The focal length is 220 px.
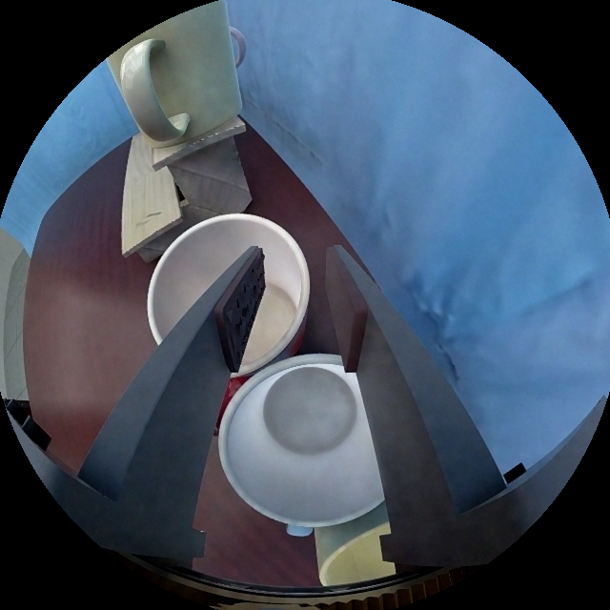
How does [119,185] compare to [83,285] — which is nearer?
[83,285]

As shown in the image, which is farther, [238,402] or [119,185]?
[119,185]

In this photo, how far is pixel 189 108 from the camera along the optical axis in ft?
0.262

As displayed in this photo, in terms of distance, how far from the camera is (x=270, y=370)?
7.9 centimetres

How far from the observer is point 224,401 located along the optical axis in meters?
0.139

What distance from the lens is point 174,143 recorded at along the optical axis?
0.326 ft

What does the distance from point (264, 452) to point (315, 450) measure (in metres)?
0.052

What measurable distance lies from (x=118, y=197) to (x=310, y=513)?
0.439 m

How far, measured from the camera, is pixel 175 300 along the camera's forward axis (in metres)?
0.111

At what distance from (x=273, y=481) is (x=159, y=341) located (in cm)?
9.0

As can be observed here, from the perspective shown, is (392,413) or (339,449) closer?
(392,413)

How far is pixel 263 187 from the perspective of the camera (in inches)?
8.93

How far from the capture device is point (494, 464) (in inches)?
0.49

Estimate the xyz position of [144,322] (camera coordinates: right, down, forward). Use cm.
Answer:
(-16.2, 1.8, 17.9)

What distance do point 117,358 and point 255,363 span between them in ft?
0.663

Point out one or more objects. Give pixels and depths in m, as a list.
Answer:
- pale yellow mug (174, 94): 0.067 m

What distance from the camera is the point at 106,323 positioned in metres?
0.177

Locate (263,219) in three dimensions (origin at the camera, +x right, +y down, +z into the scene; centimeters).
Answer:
(-2.0, -4.2, 10.0)
